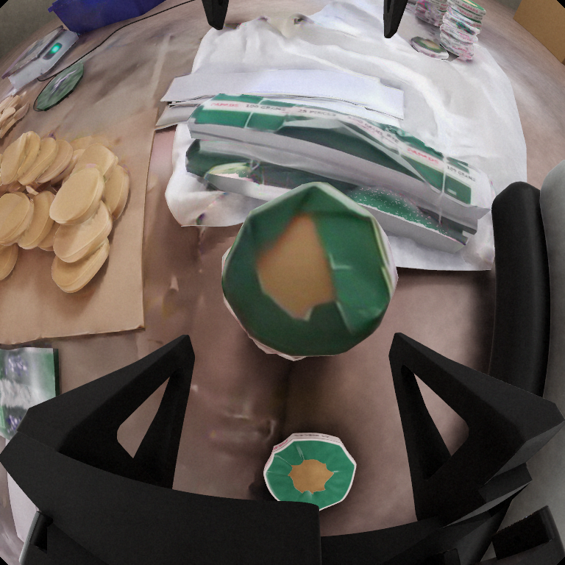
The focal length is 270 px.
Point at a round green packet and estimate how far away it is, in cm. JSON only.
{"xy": [340, 294], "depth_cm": 13.9}
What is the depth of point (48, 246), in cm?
27.9
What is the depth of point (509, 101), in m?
0.360
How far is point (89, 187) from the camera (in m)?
0.268
